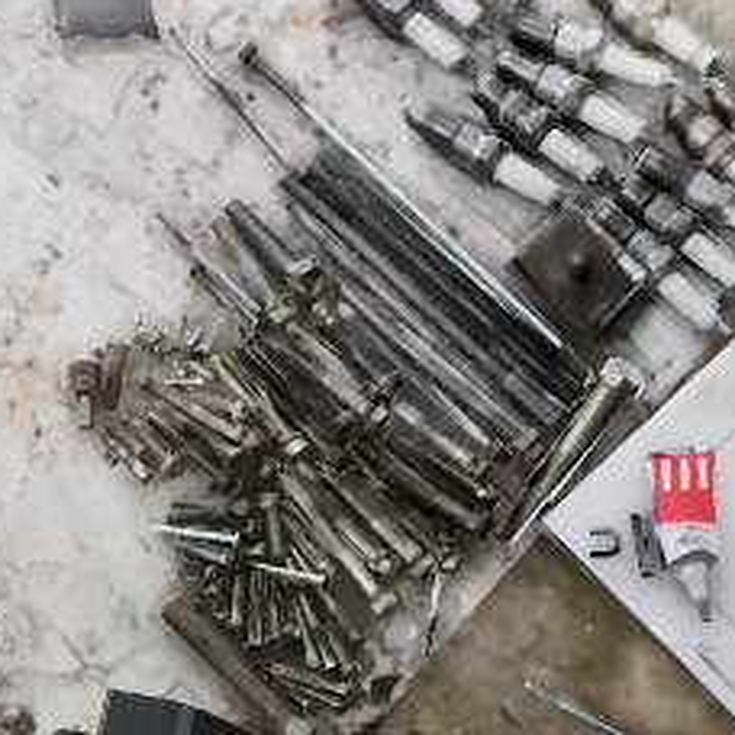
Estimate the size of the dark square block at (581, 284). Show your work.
Actual size ≈ 4.9 cm
Edge pixels: (531, 235), (612, 315)
Apparent size = sqrt((612 - 531)^2 + (315 - 235)^2) = 114 px
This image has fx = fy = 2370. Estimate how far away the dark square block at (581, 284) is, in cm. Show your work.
Distance from the camera = focal length * actual size / apparent size = 2370 * 4.9 / 114 = 101.9 cm
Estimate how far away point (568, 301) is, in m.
1.009
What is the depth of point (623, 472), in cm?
101.1
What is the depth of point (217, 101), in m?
1.028
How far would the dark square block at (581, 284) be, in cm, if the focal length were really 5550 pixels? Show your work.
Distance from the camera = focal length * actual size / apparent size = 5550 * 4.9 / 114 = 238.6 cm
